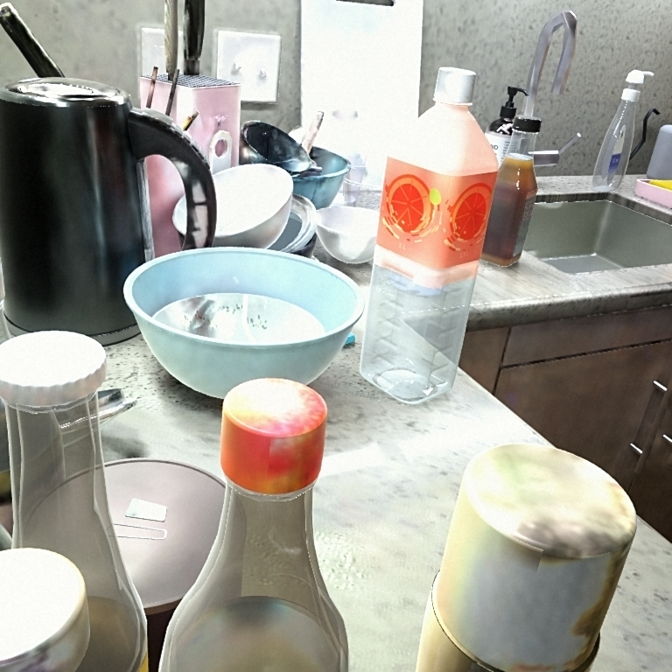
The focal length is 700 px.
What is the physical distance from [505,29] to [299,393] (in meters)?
1.451

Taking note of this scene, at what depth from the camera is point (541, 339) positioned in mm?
1027

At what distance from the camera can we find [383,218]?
0.640 metres

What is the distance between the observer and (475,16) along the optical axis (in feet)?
4.630

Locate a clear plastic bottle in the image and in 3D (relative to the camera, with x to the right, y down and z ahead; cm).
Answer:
[409, 283], at (6.6, -4.8, 63.9)

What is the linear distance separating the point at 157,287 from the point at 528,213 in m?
0.603

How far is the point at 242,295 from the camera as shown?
0.737 metres

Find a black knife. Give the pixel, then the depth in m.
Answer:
[195, 28], 0.892 m

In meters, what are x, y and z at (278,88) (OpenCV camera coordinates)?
(-0.105, -0.455, 1.293)

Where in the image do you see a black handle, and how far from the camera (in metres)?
(41,56), 0.785 metres

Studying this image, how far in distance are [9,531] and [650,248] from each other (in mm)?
1501

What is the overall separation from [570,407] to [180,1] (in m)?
0.921

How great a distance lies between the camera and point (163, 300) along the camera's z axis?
704 mm

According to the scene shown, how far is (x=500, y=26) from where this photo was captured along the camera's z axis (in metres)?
1.447

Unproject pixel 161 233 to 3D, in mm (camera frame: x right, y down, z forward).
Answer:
(-216, -127, 871)

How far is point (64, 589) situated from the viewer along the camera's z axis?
138 millimetres

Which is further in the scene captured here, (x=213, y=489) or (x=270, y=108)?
(x=270, y=108)

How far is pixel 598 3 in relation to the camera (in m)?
1.531

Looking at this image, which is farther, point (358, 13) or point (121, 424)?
point (358, 13)

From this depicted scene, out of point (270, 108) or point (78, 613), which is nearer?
point (78, 613)
